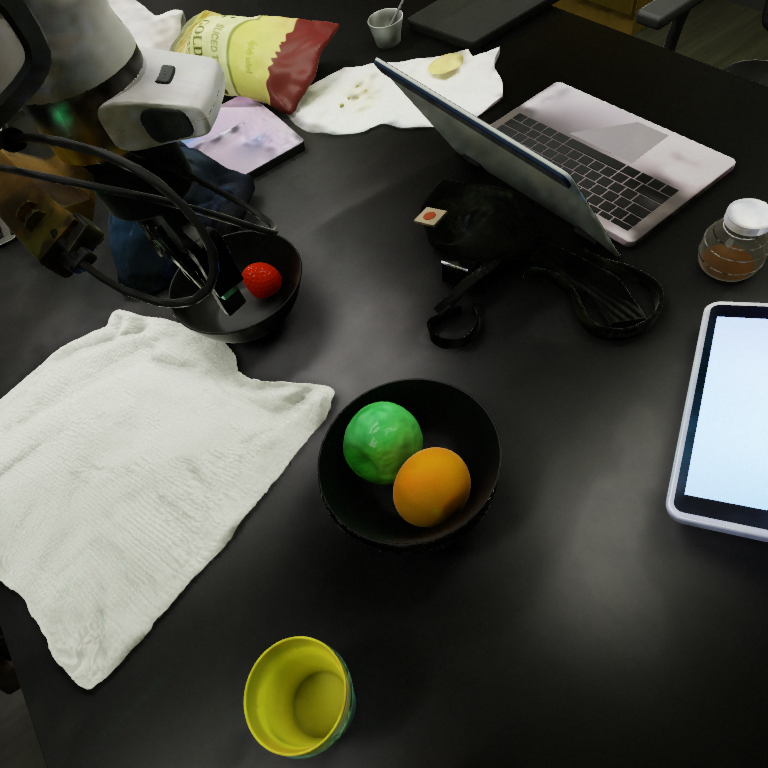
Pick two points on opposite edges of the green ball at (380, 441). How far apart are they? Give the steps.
Actual size: about 7.8 cm
Endpoints: (355, 472), (406, 410)
Size in the image = sqrt((406 - 355)^2 + (472 - 410)^2) = 80 px
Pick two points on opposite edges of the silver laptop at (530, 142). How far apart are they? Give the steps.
Actual size: about 40.2 cm
Endpoints: (394, 82), (680, 209)
Size in the image = sqrt((680 - 394)^2 + (209 - 82)^2) = 313 px
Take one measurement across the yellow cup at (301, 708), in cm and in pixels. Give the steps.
Actual size: about 8.2 cm
Endpoints: (270, 647), (320, 745)
Size in the image = sqrt((320 - 270)^2 + (745 - 647)^2) = 110 px
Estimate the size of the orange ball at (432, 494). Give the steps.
Actual size: about 7.0 cm
Endpoints: (432, 447), (432, 527)
Size in the image = 527 - 447 = 80 px
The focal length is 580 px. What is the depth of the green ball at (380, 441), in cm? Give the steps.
Depth = focal length * actual size / size in the image = 580 * 7.8 / 80 = 56.5 cm
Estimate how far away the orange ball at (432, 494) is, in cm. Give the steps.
Depth = focal length * actual size / size in the image = 580 * 7.0 / 80 = 50.8 cm
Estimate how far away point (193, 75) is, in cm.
39.3
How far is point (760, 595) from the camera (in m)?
0.507
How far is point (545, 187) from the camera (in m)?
0.665
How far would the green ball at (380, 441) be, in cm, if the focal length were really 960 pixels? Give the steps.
Depth = focal length * actual size / size in the image = 960 * 7.8 / 80 = 93.6 cm
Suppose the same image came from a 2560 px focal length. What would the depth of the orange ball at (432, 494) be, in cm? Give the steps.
Depth = focal length * actual size / size in the image = 2560 * 7.0 / 80 = 224.0 cm
